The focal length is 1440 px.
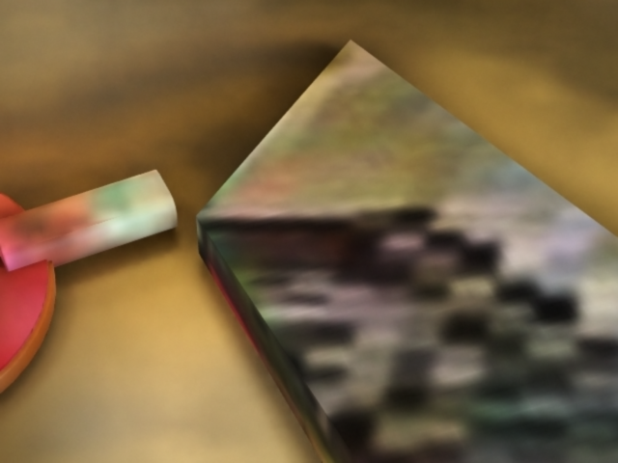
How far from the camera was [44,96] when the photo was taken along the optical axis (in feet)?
2.095

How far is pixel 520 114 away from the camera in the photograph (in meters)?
0.633

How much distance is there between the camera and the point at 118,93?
64.1 centimetres

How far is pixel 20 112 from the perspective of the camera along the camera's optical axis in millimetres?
631

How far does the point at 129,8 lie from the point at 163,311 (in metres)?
0.192

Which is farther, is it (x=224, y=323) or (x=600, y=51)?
(x=600, y=51)

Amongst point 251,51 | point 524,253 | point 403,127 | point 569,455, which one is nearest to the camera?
point 569,455

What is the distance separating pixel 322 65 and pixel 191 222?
0.114 metres

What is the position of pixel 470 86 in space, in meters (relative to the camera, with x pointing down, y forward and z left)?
(-0.065, 0.646, -0.072)

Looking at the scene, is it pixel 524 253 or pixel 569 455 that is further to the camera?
pixel 524 253

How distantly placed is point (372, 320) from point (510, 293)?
0.169 ft

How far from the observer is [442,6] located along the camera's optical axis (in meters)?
0.687

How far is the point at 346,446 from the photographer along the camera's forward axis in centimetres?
47.0

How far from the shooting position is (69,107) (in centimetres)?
63.4

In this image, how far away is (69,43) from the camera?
2.181 feet

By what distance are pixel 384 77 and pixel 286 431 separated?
18.6cm

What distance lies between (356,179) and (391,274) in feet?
0.190

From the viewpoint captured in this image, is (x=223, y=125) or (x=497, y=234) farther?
(x=223, y=125)

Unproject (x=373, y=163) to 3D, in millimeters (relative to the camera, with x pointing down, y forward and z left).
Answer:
(-27, 580, -26)

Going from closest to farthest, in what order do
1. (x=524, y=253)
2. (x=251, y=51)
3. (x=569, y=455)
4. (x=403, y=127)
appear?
(x=569, y=455) < (x=524, y=253) < (x=403, y=127) < (x=251, y=51)

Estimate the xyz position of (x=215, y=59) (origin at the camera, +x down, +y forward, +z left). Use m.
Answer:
(-0.079, 0.658, 0.042)

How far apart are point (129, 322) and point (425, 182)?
0.420 ft

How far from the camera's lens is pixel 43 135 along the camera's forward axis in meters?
0.621
